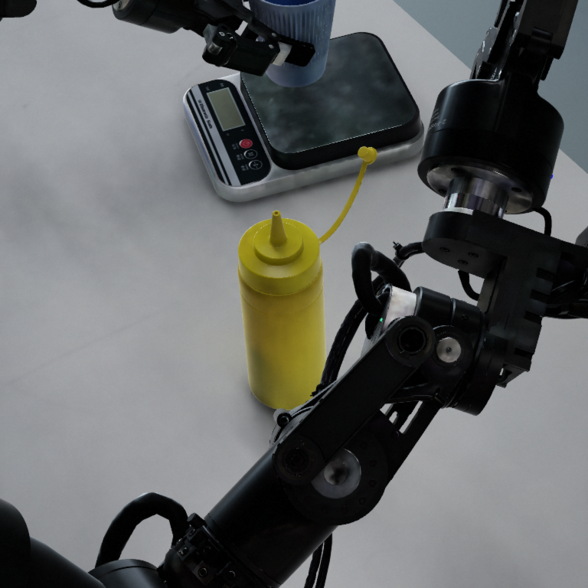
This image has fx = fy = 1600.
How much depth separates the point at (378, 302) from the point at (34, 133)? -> 2.1 ft
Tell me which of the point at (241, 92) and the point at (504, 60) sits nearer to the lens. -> the point at (504, 60)
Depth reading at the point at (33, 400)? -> 4.3 ft
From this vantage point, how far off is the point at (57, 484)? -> 4.1 ft
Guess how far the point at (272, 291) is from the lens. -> 3.9 ft
